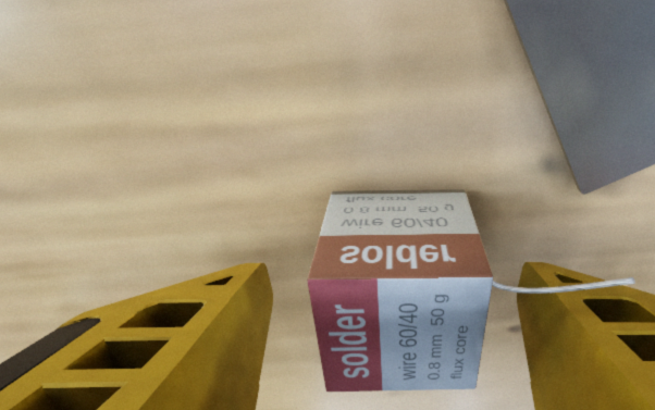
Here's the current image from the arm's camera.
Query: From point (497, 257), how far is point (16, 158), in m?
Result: 0.128 m.
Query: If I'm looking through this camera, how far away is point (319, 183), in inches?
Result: 4.0 in.
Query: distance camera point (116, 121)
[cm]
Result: 10.2 cm.
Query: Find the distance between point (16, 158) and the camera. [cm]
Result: 11.2 cm.
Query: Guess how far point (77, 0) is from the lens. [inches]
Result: 3.5 in.
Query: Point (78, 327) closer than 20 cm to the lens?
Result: Yep.
